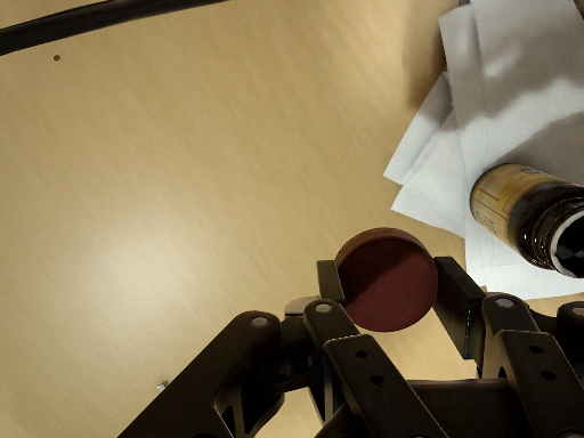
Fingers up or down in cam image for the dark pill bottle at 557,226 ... Up.
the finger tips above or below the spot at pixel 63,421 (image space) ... Above.
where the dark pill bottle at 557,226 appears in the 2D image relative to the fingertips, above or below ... Above.
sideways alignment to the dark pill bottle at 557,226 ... Right by 3.4 inches.
